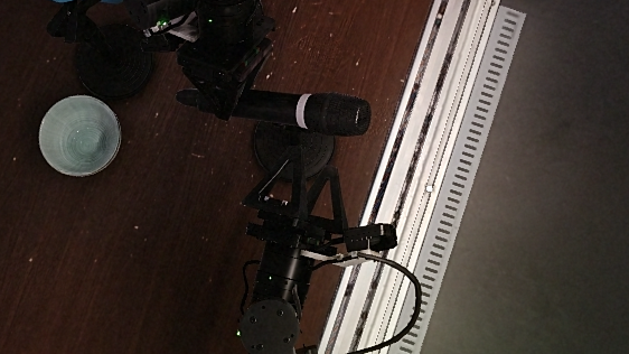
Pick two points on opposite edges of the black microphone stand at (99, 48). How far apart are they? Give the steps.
True span ≈ 9.3 cm
Edge pixels: (77, 64), (131, 26)
Span in the image = √((131 − 77)² + (64 − 26)²) = 66 px
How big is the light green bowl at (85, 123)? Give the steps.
True span ≈ 11.2 cm
Edge pixels: (38, 136), (120, 136)
Span in the image = 120 − 38 = 82 px
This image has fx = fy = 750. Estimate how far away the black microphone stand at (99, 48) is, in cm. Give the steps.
Distance from the camera = focal length × true span / span in the image = 750 × 9.3 / 66 = 105.7 cm
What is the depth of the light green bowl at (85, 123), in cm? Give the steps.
Distance from the camera = focal length × true span / span in the image = 750 × 11.2 / 82 = 102.4 cm
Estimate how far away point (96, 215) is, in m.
1.049
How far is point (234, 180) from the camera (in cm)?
105.0
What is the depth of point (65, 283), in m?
1.037
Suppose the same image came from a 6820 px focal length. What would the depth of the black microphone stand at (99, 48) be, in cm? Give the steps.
Distance from the camera = focal length × true span / span in the image = 6820 × 9.3 / 66 = 961.0 cm
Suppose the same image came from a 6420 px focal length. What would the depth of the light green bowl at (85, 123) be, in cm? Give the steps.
Distance from the camera = focal length × true span / span in the image = 6420 × 11.2 / 82 = 876.9 cm
